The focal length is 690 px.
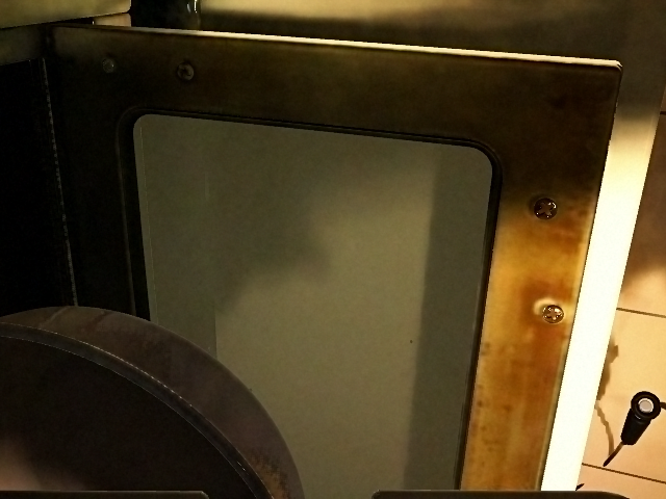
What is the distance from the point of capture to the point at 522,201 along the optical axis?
0.22 meters

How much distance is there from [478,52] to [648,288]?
114.1 cm

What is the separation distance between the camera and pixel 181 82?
238 millimetres

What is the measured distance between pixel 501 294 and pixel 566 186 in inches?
1.70

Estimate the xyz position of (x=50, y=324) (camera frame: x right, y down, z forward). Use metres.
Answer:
(-0.056, 0.015, 0.137)

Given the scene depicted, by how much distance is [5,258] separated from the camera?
29.0 cm

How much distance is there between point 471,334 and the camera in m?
0.25

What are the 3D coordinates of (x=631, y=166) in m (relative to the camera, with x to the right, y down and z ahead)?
(0.117, -0.032, 0.271)

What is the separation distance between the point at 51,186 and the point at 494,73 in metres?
0.17

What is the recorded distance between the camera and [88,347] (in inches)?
4.99

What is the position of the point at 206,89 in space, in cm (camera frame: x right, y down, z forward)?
(-4.3, -5.5, 23.6)

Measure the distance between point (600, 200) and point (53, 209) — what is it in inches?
8.62

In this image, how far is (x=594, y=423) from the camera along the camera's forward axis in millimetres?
1357

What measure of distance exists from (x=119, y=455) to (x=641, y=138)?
0.22 m

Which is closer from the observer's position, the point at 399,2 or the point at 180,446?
the point at 180,446

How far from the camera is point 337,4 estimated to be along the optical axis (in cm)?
28.2

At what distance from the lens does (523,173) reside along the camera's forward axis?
0.22 m

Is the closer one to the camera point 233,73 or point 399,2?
point 233,73

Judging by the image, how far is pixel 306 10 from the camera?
11.28 inches

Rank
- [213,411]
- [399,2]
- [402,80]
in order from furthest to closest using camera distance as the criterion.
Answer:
[399,2] > [402,80] > [213,411]

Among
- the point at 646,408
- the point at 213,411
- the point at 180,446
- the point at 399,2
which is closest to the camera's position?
the point at 213,411

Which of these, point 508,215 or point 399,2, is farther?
point 399,2
